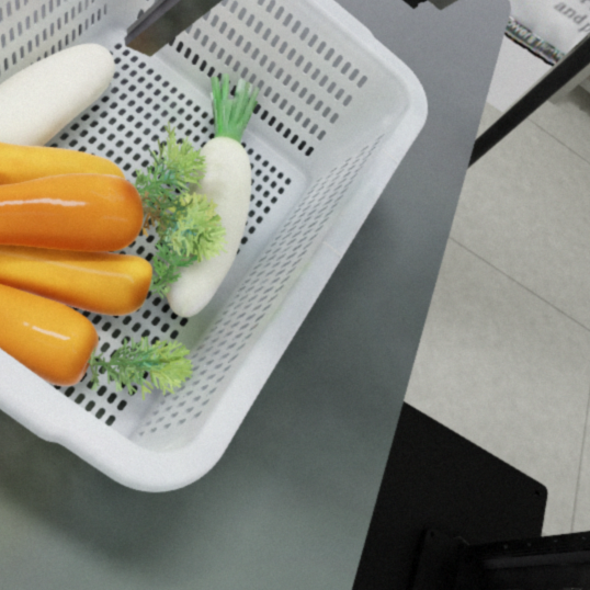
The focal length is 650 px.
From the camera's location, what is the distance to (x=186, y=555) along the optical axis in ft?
1.180

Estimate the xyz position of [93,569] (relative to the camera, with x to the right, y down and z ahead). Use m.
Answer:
(-0.109, 0.149, 0.334)

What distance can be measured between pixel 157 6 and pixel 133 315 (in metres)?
0.205

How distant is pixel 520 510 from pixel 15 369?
0.941 m

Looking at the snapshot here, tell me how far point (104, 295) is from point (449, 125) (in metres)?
0.398

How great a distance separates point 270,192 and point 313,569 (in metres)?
0.269

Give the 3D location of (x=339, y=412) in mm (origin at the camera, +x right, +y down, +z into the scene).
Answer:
(30, 82, 447)

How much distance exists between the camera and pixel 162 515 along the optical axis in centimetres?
36.3

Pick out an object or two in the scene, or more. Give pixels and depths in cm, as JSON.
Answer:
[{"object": "white plastic basket", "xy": [262, 281], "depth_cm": 40.1}, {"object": "orange carrot", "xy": [104, 222], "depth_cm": 35.1}, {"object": "white radish", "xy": [29, 98], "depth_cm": 38.8}]

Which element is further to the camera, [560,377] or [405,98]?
[560,377]

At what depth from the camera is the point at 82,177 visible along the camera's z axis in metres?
0.355

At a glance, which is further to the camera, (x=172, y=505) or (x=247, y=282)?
(x=247, y=282)

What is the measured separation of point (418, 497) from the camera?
94.3 centimetres

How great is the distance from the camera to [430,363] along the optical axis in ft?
4.890

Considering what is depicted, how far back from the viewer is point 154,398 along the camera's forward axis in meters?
0.385

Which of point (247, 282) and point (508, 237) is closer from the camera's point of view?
point (247, 282)

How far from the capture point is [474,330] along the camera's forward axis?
5.233 ft

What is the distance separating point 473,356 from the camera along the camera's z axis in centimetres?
155.8
